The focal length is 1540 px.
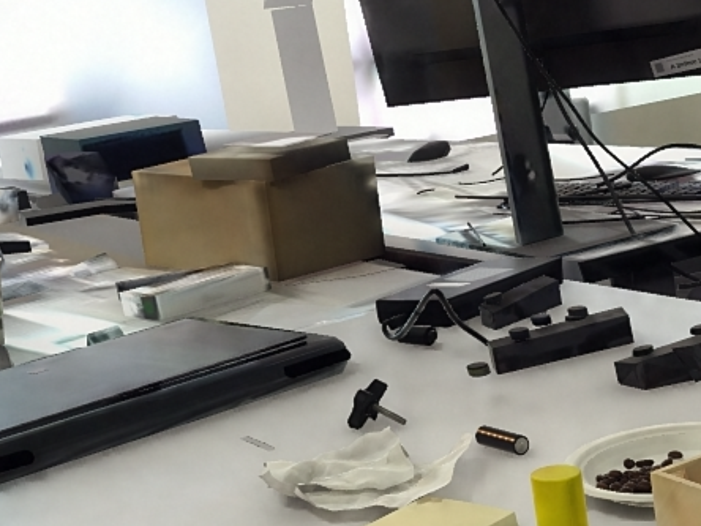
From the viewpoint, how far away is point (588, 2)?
6.105 ft

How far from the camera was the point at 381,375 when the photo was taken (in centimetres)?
138.9

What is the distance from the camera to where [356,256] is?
78.75 inches

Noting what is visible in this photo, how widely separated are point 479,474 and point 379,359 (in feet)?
1.29

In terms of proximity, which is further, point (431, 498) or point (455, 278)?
point (455, 278)

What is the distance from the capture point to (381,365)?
56.07 inches

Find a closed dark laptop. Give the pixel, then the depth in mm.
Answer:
(112,381), 1391 mm

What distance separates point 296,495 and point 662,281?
1.29 meters

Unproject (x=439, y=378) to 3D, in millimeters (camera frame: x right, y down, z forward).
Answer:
(79, 101, 1344)

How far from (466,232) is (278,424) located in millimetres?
805

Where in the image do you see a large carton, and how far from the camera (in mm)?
(332,236), 1979 mm

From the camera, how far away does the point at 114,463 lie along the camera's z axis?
4.085 ft

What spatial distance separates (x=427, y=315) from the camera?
1.54m

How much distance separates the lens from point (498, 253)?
1896 mm

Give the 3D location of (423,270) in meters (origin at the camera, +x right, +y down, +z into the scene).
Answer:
(0.094, 0.010, 1.943)

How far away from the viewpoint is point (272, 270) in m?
1.95

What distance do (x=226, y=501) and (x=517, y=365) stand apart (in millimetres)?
331
